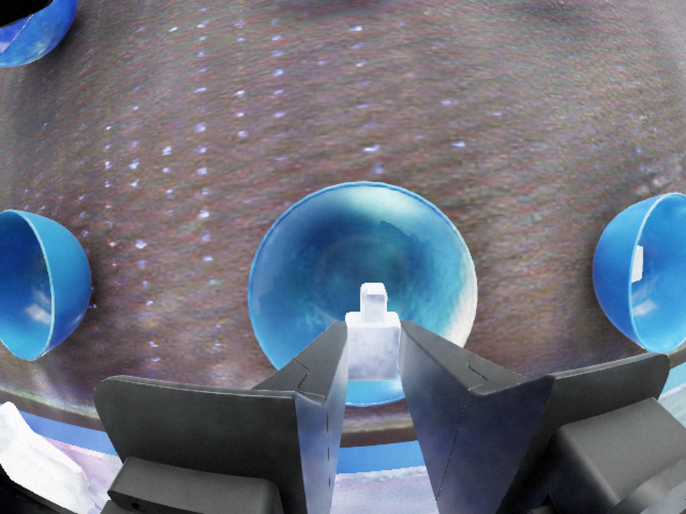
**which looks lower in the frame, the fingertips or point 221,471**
Point 221,471.

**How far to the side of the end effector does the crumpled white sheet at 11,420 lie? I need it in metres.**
Left: 0.267 m.

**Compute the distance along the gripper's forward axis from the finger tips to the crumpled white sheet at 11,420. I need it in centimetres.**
Approx. 1.8 cm.

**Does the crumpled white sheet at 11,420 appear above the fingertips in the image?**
No.

